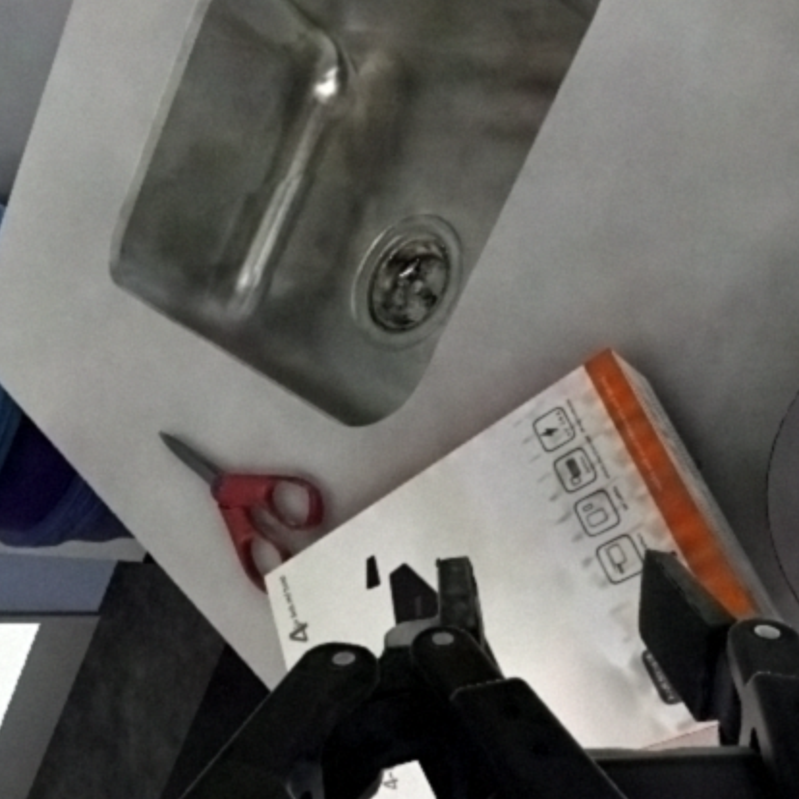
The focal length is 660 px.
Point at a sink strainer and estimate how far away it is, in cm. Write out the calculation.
Position in the image: (423, 265)
Opposite edges: (388, 327), (432, 239)
Apparent size = √((432 - 388)² + (327 - 239)²) = 98 px
True size ≈ 8.0 cm
Depth = focal length × true size / apparent size = 660 × 8.0 / 98 = 53.9 cm
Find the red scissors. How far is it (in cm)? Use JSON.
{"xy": [236, 506], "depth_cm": 40.4}
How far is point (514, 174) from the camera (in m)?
0.50
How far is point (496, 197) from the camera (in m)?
0.51
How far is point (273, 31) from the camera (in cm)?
58.3
